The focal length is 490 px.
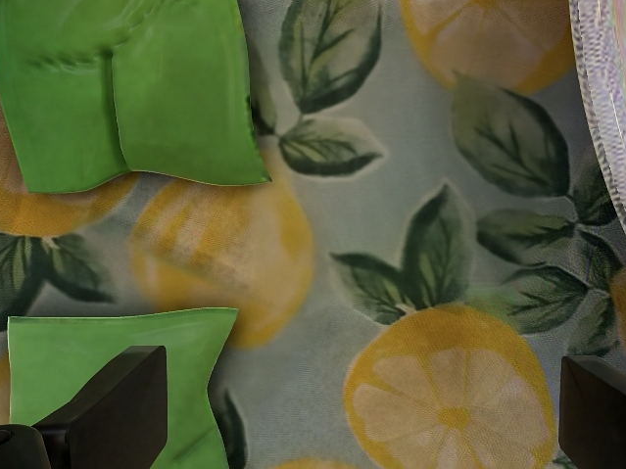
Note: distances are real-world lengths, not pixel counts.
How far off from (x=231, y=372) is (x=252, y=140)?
0.088m

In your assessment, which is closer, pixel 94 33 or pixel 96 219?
pixel 94 33

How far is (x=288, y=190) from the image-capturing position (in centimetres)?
18.0

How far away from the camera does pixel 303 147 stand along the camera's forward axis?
0.179 metres

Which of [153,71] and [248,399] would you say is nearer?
[153,71]

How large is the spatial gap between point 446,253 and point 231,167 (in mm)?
84

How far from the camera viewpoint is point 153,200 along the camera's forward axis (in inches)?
7.25

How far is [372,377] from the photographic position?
182 millimetres

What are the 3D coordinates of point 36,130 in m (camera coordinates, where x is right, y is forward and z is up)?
(-0.094, 0.171, 0.035)

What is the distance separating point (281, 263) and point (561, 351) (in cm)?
11.1

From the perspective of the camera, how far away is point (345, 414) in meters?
0.187

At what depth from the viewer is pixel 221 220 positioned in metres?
0.183

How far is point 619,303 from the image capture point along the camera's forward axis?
0.581 ft

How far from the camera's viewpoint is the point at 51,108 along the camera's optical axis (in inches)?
6.47

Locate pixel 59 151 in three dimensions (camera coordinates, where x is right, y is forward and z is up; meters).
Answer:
(-0.087, 0.171, 0.029)

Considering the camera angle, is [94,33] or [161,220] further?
[161,220]

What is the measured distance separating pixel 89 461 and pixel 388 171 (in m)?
0.133

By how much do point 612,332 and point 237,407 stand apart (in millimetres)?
146

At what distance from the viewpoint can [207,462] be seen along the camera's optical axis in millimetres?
180

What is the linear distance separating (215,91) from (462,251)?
4.12 inches

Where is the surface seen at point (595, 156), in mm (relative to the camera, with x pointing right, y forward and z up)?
(104, 173, 29)
